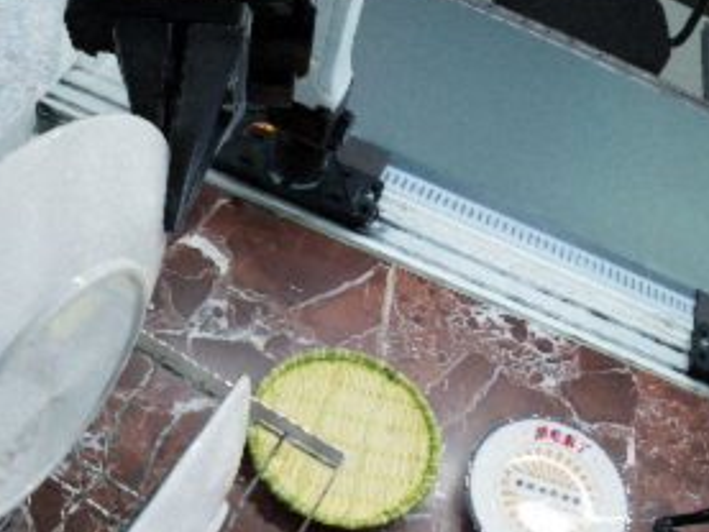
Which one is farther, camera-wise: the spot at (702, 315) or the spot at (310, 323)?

The spot at (702, 315).

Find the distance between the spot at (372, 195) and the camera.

Approximately 92.8 cm.

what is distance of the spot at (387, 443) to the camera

Approximately 76.9 cm.

